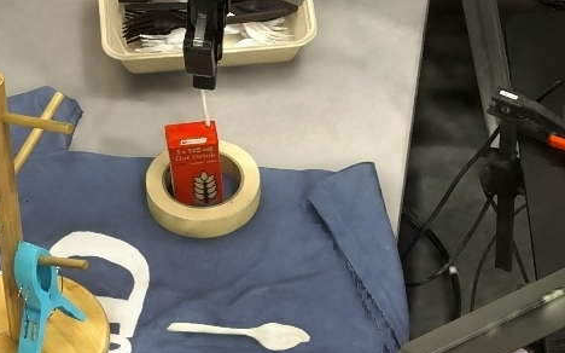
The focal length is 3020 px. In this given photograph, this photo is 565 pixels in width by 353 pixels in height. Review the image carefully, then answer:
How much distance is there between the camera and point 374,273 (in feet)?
9.549

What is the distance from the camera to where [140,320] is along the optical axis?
288.2 centimetres

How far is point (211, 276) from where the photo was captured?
9.585ft

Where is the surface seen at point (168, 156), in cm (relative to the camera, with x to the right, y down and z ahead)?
(-11.3, -2.0, 300.0)

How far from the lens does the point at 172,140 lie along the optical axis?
2.931 metres

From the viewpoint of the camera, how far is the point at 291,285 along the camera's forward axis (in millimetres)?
2906

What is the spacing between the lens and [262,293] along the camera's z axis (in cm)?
290.3

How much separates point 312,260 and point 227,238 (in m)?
0.089

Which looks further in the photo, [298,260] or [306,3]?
[306,3]

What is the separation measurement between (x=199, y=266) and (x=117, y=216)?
0.347 feet

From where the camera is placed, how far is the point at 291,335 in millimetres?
2858

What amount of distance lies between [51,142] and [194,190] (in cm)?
16.9

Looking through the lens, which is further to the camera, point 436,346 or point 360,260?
point 360,260

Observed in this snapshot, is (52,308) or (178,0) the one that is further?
(178,0)

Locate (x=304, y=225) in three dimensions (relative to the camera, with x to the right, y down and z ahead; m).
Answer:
(0.022, 0.048, 2.962)

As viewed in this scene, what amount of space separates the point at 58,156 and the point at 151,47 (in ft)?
0.556

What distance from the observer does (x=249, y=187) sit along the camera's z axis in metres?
2.968
